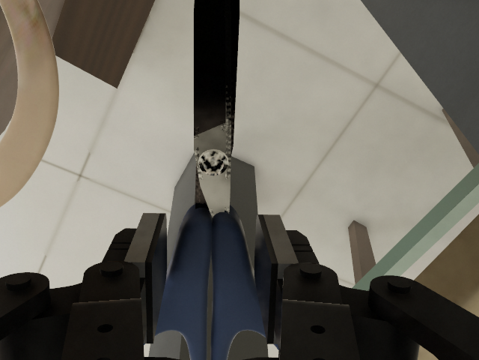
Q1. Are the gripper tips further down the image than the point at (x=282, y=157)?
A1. yes

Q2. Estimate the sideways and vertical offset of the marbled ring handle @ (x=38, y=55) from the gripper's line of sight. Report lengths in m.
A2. 0.062 left, 0.055 up

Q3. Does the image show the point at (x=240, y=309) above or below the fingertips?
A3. below

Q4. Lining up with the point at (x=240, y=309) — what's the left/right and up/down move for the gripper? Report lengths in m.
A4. 0.010 right, 0.025 down

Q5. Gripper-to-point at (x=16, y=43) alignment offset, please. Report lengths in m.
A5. 0.069 left, 0.059 up

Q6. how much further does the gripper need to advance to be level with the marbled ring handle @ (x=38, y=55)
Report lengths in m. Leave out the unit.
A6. 0.051

